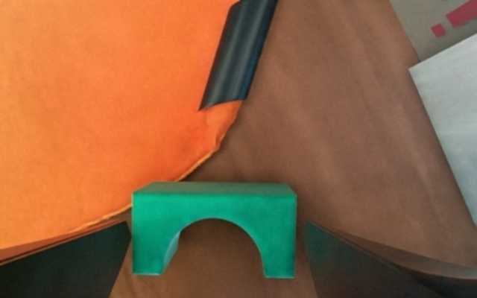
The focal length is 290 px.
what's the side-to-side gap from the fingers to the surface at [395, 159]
Seen from the wrist camera, the surface at [395, 159] is offset from the fingertips by 79 mm to the right.
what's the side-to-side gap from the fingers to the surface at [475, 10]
Seen from the wrist camera, the surface at [475, 10] is offset from the fingertips by 83 mm to the right.
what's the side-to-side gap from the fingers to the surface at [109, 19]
Seen from the wrist camera, the surface at [109, 19] is offset from the fingertips by 53 mm to the left.
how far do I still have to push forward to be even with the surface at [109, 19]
In the pointing direction, the distance still to close between the jaws and the surface at [109, 19] is 71 mm.
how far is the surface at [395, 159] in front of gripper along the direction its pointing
The surface at [395, 159] lies ahead of the gripper tips, along the gripper axis, by 23 mm.
